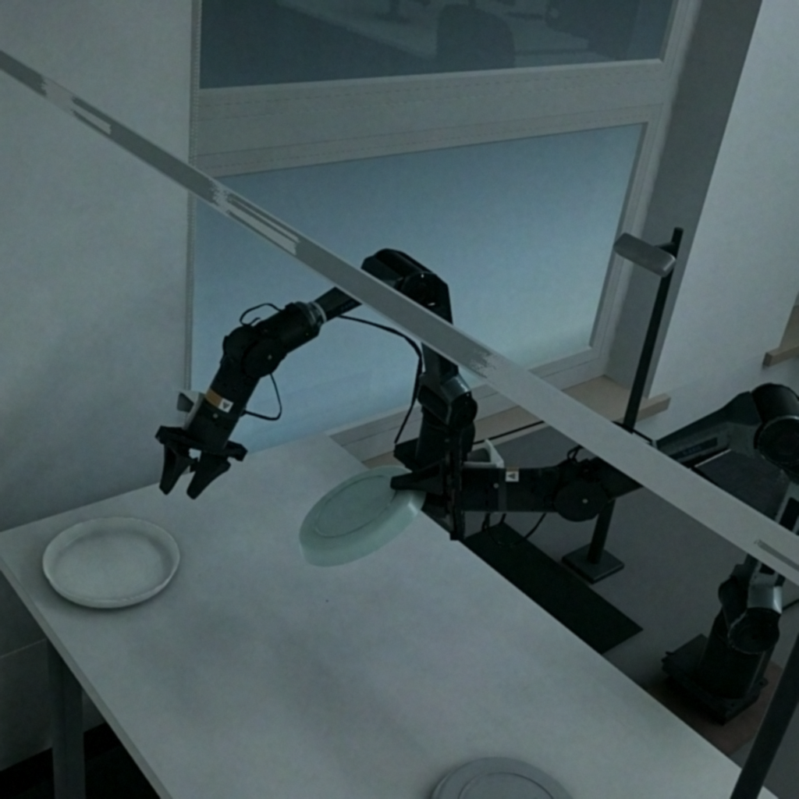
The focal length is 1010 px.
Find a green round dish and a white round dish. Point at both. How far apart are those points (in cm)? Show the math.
Green round dish: at (364, 498), depth ≈ 131.4 cm
White round dish: at (81, 552), depth ≈ 145.2 cm
Offset in the image plane ≈ 42.0 cm
Depth offset = 145.2 − 131.4 = 13.8 cm
Straight-line distance = √(offset in the image plane² + depth offset²) = √(42.0² + 13.8²) = 44.2 cm
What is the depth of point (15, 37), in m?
1.309
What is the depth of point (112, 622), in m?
1.347
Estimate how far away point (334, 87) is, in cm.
187.3
